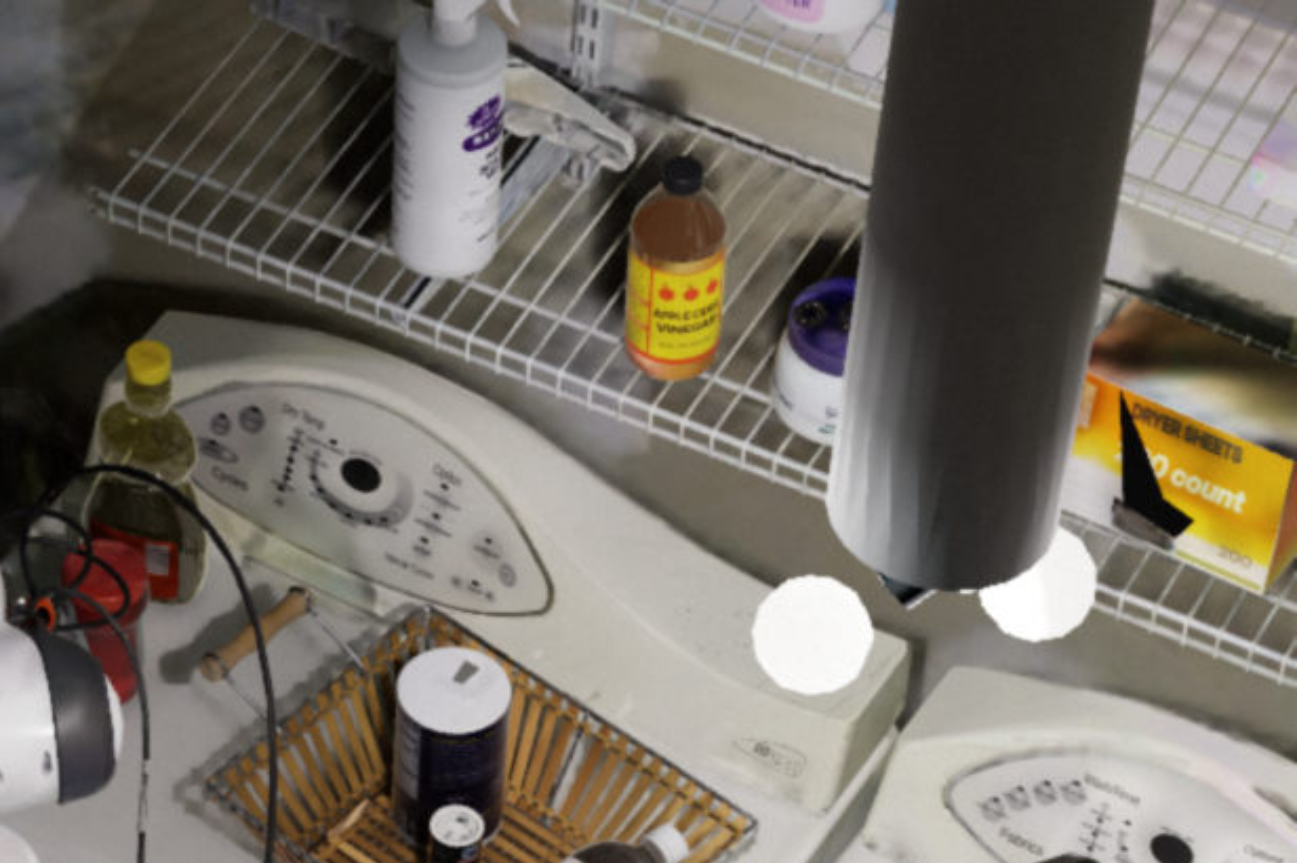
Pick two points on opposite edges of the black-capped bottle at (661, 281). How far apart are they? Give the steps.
True size ≈ 7.0 cm
Opposite edges: (627, 280), (723, 285)
Apparent size = √((723 − 627)² + (285 − 280)²) = 96 px
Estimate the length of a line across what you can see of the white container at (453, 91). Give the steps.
True size ≈ 8.0 cm
Opposite edges: (393, 142), (502, 146)
Apparent size = √((502 − 393)² + (146 − 142)²) = 109 px
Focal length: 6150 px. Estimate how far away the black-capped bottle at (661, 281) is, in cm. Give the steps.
Distance = focal length × true size ÷ apparent size = 6150 × 7.0 ÷ 96 = 448.4 cm
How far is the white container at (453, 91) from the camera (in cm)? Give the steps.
Distance = focal length × true size ÷ apparent size = 6150 × 8.0 ÷ 109 = 451.4 cm
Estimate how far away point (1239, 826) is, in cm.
450.3
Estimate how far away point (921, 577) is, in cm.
299.8
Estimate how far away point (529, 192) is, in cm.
473.0
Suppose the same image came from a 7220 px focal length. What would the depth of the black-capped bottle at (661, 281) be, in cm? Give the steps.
Distance = focal length × true size ÷ apparent size = 7220 × 7.0 ÷ 96 = 526.5 cm
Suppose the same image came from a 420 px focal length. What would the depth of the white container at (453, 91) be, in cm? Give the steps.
Distance = focal length × true size ÷ apparent size = 420 × 8.0 ÷ 109 = 30.8 cm
